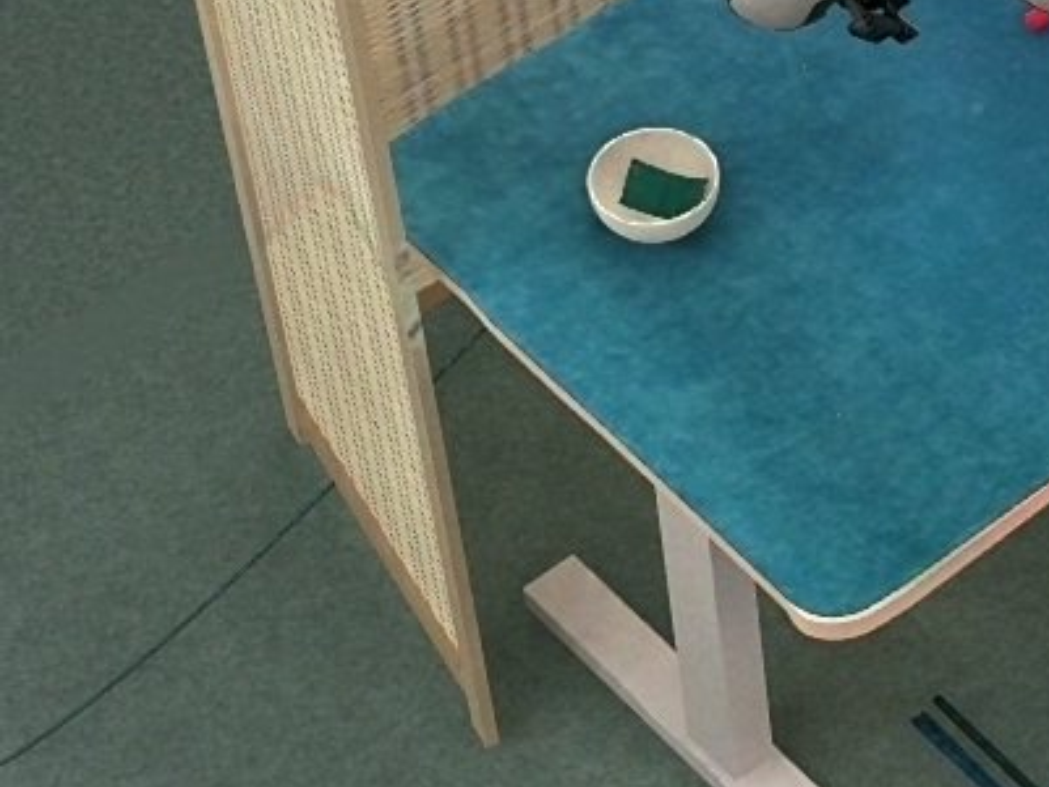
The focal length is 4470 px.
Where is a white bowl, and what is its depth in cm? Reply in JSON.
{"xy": [616, 158], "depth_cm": 406.4}
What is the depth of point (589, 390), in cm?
393.8
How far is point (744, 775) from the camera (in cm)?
445.3
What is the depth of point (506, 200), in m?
4.09
